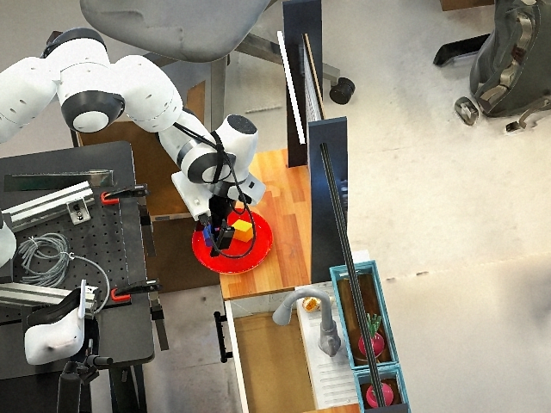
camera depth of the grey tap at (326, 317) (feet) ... 12.9
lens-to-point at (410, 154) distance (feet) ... 16.7
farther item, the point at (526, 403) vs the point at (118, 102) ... point at (526, 403)
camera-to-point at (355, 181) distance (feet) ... 16.6
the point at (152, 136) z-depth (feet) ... 15.5
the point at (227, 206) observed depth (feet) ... 13.2
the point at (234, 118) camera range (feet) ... 12.9
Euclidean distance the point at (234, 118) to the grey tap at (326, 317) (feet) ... 1.5
